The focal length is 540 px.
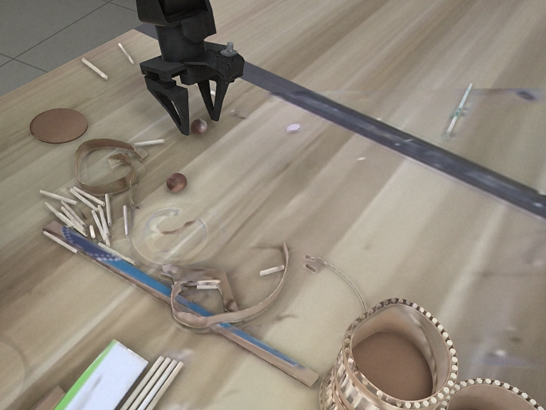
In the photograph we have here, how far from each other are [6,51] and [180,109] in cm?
182.2

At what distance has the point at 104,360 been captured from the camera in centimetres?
49.5

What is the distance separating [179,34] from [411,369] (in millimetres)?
455

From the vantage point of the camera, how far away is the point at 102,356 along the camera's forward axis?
49.7cm

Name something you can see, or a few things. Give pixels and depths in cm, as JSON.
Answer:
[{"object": "blue strip", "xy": [53, 229], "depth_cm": 61.5}, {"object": "slatted basket", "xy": [398, 366], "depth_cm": 48.2}, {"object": "plain brown disc", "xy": [59, 126], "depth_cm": 73.9}, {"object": "brown cardboard sheet", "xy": [44, 404], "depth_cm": 46.3}, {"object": "white green package", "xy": [109, 371], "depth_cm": 48.8}]

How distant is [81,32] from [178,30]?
1889mm

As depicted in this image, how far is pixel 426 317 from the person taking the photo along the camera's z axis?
473 millimetres

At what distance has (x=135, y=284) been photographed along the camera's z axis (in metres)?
0.574

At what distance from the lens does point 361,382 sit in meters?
0.430

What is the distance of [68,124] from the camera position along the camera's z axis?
74.4 cm

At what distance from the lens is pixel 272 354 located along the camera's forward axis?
0.533 meters

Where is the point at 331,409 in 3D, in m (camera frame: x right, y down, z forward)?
(0.052, 0.182, 0.483)

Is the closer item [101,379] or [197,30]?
[101,379]

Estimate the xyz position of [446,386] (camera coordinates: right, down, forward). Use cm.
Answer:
(13.8, 14.5, 43.2)

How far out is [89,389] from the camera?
0.474 meters

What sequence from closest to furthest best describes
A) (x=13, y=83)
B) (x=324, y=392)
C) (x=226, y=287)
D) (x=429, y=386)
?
(x=429, y=386) → (x=324, y=392) → (x=226, y=287) → (x=13, y=83)

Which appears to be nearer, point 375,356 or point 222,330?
point 375,356

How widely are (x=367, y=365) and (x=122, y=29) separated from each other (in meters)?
2.225
